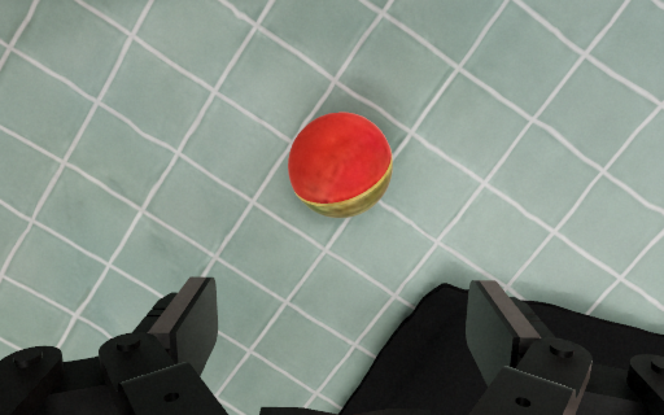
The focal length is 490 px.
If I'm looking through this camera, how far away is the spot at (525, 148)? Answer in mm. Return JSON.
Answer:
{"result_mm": 247}
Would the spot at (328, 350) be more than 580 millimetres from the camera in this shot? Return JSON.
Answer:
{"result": false}
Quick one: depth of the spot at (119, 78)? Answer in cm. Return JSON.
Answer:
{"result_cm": 24.2}
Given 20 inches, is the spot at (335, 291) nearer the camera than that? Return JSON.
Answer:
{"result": true}
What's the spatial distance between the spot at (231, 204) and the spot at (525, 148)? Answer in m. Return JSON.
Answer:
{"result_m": 0.154}
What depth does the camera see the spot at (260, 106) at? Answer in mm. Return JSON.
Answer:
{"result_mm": 244}
